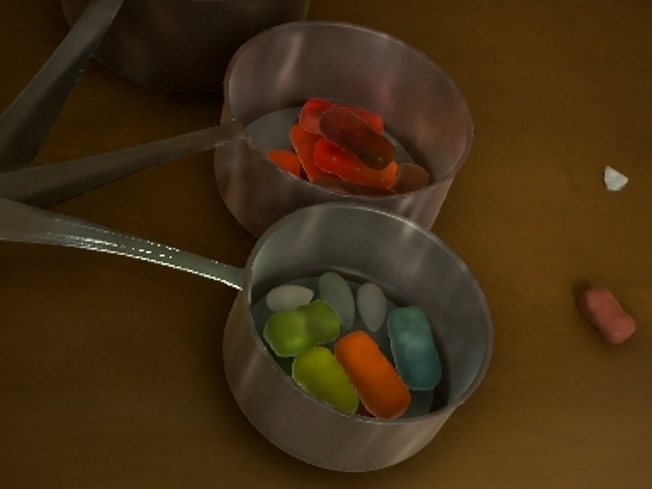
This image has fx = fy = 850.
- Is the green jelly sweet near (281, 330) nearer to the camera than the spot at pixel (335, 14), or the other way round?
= green jelly sweet near (281, 330)
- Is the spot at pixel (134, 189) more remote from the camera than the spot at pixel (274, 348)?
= Yes
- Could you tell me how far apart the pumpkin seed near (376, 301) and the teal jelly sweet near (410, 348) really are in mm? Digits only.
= 19
